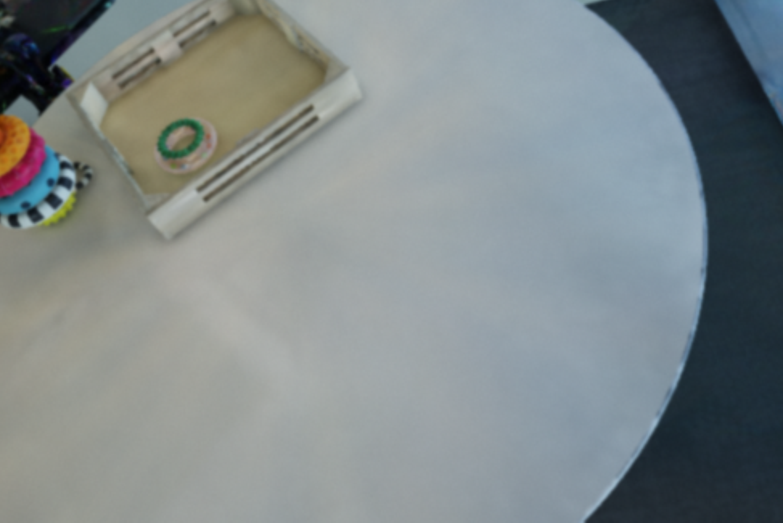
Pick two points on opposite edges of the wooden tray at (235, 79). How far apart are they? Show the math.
Real span ≈ 30.1 cm
Edge pixels: (114, 168), (305, 28)
Span in the image = √((305 − 114)² + (168 − 28)²) = 237 px
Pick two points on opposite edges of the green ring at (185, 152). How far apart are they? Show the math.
Real span ≈ 6.4 cm
Edge pixels: (157, 150), (203, 127)
Span in the image = √((203 − 157)² + (150 − 127)²) = 51 px
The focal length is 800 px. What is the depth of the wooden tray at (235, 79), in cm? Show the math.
Distance = focal length × real span / span in the image = 800 × 30.1 / 237 = 101.6 cm
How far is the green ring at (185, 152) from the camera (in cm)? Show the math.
Distance = focal length × real span / span in the image = 800 × 6.4 / 51 = 100.4 cm
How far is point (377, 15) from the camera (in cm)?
109.7
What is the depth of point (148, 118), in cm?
108.9
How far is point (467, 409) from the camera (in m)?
0.749
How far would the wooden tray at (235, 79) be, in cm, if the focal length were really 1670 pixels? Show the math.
Distance = focal length × real span / span in the image = 1670 × 30.1 / 237 = 212.1 cm
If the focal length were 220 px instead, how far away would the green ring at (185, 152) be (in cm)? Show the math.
Distance = focal length × real span / span in the image = 220 × 6.4 / 51 = 27.6 cm
